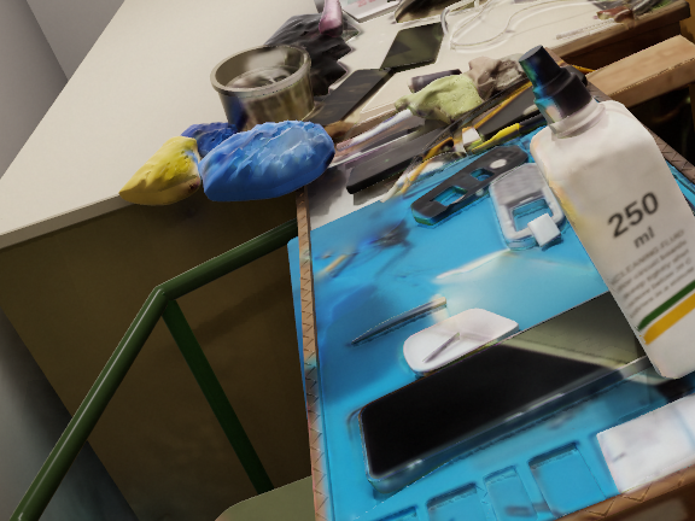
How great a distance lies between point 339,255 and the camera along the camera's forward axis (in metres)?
0.822

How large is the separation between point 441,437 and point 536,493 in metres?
0.078

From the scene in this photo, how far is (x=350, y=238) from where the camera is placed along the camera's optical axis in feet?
2.759

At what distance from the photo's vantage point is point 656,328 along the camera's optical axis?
478 mm

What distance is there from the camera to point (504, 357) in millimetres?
572

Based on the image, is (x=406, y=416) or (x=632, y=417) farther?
(x=406, y=416)

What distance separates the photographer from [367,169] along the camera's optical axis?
3.056 feet

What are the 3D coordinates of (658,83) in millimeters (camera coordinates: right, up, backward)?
(325, 185, -915)

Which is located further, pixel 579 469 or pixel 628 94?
pixel 628 94

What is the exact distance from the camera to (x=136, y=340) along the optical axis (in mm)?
903

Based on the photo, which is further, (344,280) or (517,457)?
(344,280)

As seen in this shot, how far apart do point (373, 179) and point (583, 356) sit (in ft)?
1.328

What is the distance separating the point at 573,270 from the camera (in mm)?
637

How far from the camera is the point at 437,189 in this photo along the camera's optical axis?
82.6 centimetres

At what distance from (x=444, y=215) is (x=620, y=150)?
341 millimetres

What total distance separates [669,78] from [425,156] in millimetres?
272

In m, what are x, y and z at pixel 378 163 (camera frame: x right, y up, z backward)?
(0.033, 0.103, -0.934)

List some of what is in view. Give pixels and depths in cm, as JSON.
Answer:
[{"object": "black phone", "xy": [441, 426], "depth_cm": 54.4}, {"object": "tweezers", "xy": [436, 302], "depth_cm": 67.3}, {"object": "white bottle", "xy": [640, 198], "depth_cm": 45.8}]
